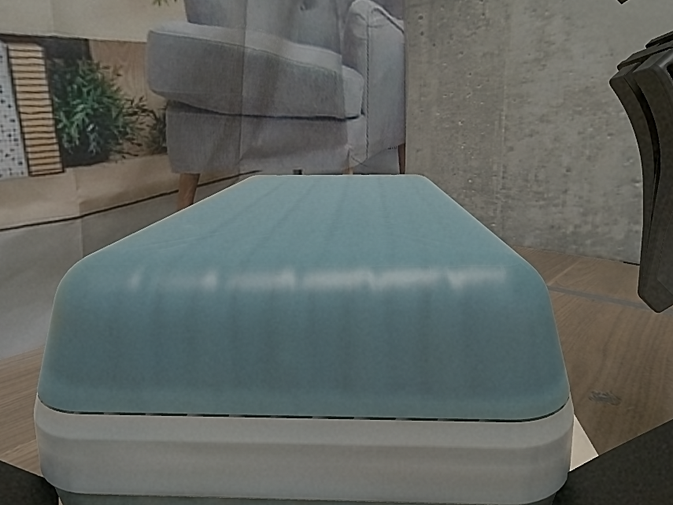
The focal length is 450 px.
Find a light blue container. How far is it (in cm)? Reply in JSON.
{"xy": [404, 369], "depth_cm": 5.9}
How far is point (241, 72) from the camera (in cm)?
63.1
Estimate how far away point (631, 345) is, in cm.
47.6
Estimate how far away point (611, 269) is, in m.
0.748
